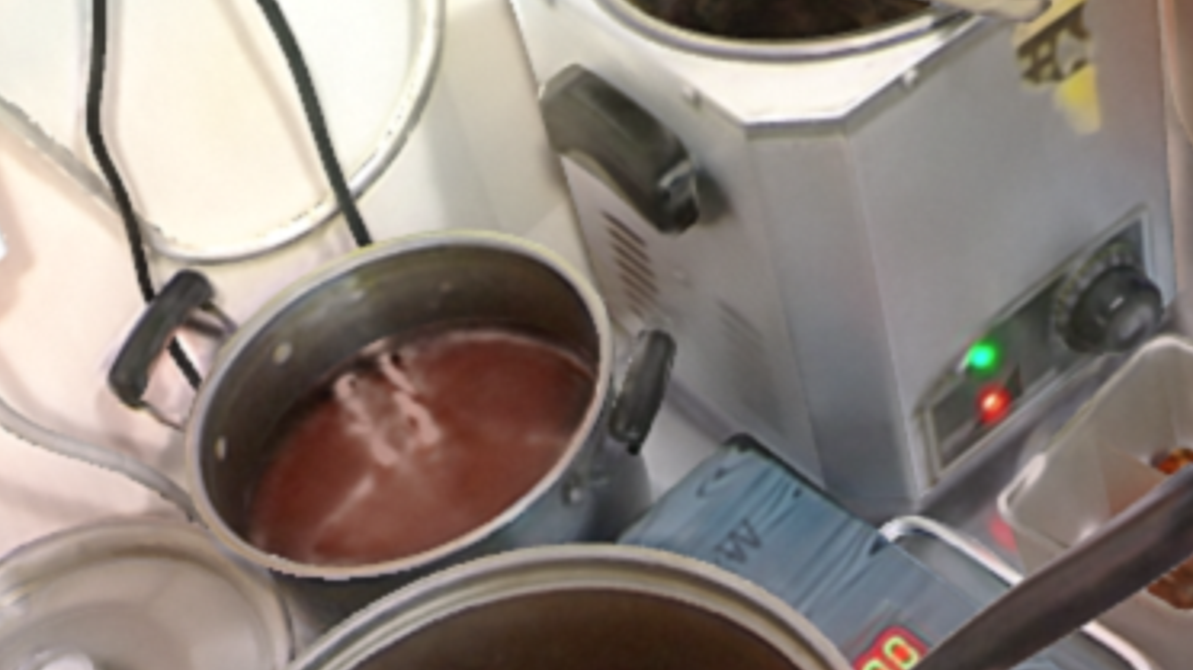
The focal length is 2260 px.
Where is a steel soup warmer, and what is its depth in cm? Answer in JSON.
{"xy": [793, 248], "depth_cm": 86.3}
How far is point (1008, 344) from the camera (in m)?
0.95
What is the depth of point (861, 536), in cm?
89.3
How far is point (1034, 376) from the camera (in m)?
0.97
